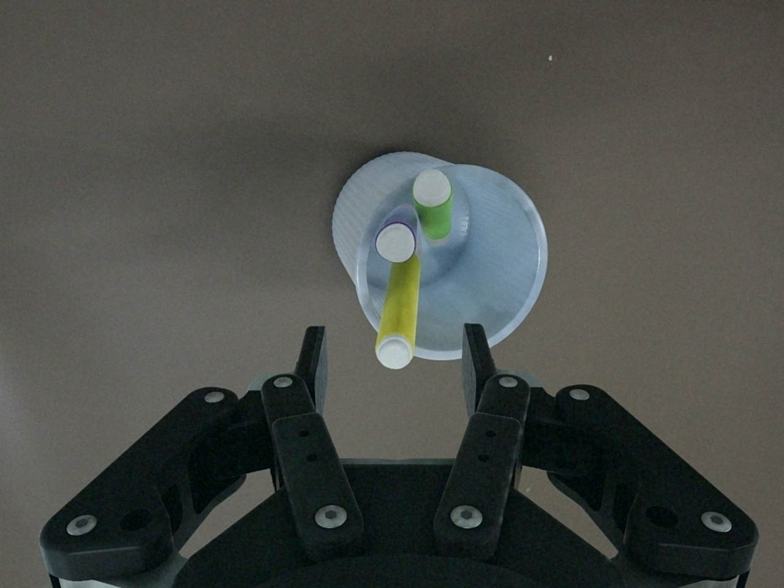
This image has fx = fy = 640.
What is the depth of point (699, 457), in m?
0.492
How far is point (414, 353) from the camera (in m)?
0.297
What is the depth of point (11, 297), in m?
0.337
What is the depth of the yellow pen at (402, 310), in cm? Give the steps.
True span ≈ 1.5 cm
Edges: (382, 309), (417, 312)
Apparent span = √((417 - 382)² + (312 - 309)²) = 35 px
Distance from the camera = focal length · true span / apparent span = 640 · 1.5 / 35 = 27.4 cm
